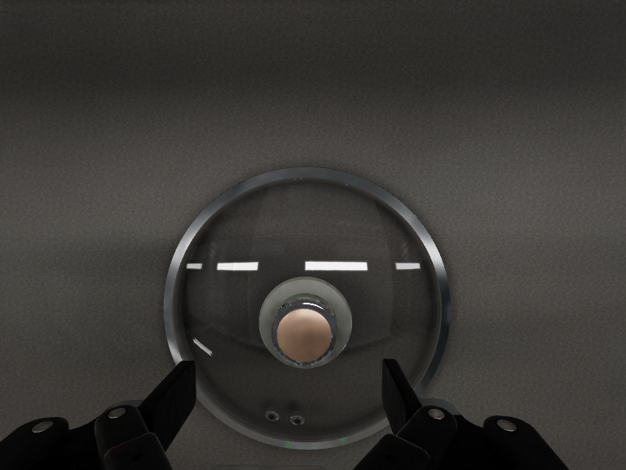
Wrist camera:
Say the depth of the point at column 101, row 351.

27.7 cm

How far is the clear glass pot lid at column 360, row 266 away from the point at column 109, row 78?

26.3 cm

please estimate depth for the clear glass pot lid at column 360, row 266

24.1 cm

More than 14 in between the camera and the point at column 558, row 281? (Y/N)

N

